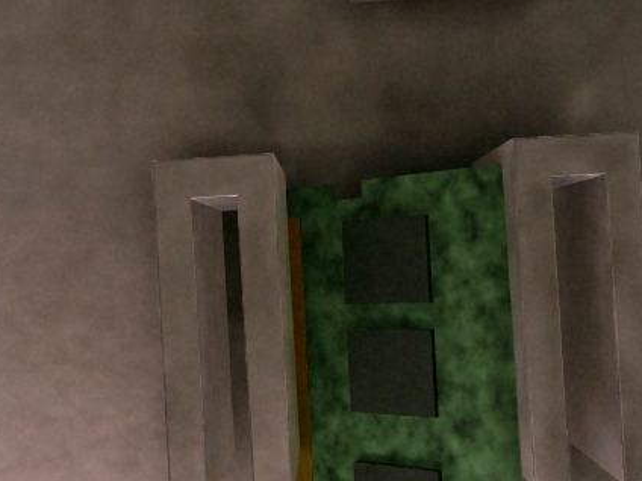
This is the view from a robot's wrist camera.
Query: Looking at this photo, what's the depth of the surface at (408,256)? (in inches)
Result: approx. 3.7 in
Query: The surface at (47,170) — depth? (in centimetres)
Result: approx. 10.8 cm
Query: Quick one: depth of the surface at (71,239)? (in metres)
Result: approx. 0.108 m
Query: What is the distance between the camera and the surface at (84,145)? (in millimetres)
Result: approx. 108 mm
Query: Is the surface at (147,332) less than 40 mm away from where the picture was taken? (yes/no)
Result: no
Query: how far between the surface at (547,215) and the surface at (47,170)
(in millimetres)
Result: approx. 64 mm
